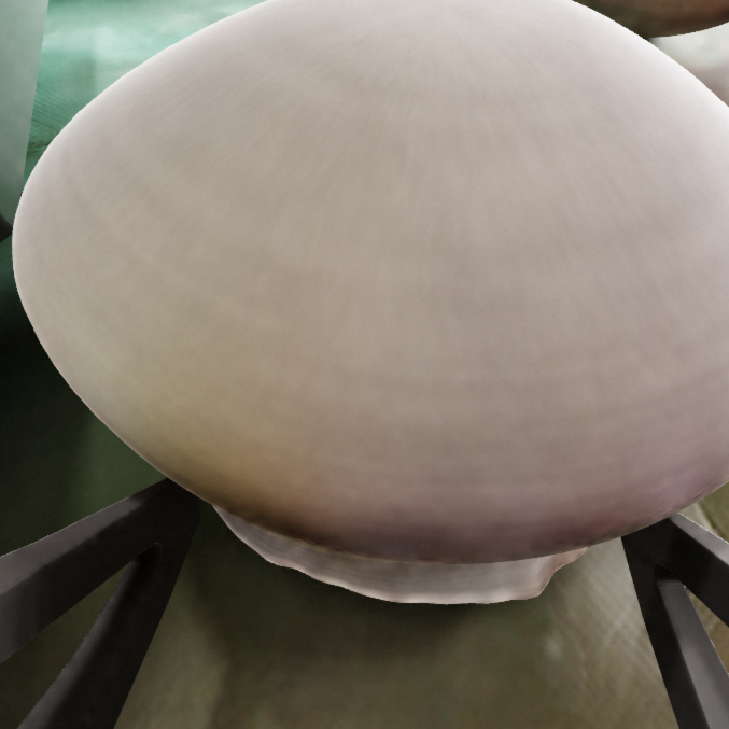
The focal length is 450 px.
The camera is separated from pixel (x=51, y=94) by 29cm.
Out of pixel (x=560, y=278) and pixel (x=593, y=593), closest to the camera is pixel (x=560, y=278).
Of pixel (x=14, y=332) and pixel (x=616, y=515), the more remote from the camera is pixel (x=14, y=332).
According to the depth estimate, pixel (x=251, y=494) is 7cm from the camera.
